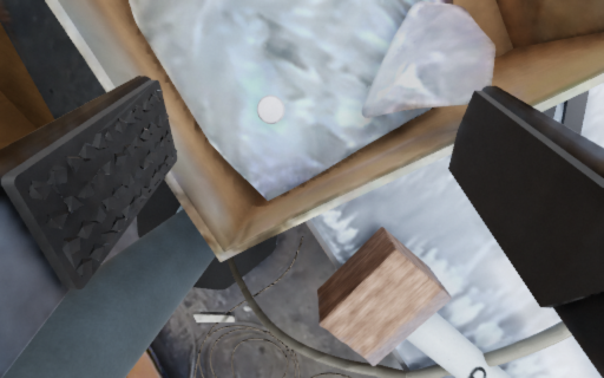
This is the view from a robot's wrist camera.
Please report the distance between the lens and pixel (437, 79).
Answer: ~14 cm
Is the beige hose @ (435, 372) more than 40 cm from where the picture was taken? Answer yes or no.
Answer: no
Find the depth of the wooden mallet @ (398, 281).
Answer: ~24 cm
